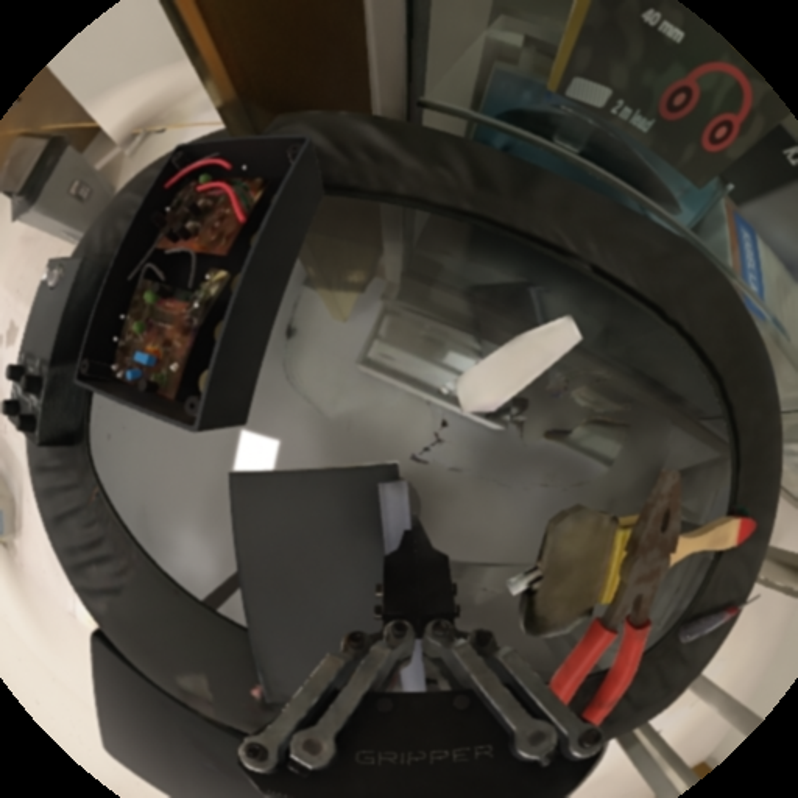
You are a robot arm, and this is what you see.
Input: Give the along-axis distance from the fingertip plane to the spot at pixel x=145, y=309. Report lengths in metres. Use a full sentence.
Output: The gripper's remaining advance to be level with the spot at pixel x=145, y=309 is 0.022 metres.
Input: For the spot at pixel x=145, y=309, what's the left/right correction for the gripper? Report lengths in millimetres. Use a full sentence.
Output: The lateral shift required before the jaws line up with the spot at pixel x=145, y=309 is 138 millimetres left.
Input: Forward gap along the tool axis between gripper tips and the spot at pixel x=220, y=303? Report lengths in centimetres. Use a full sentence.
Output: Along where the gripper points, the separation between its tips and the spot at pixel x=220, y=303 is 4.7 centimetres.
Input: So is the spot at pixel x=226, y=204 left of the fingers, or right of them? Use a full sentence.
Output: In this image, the spot at pixel x=226, y=204 sits on the gripper's left.
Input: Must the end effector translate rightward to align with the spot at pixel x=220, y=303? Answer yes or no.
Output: no
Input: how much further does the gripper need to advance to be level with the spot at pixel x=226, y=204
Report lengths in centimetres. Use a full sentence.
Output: Projected onto the approach axis, the distance from the fingertips to the spot at pixel x=226, y=204 comes to 4.9 centimetres.
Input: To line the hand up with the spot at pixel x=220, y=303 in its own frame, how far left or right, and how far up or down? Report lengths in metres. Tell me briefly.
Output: You'd move 0.104 metres left and 0.095 metres up.
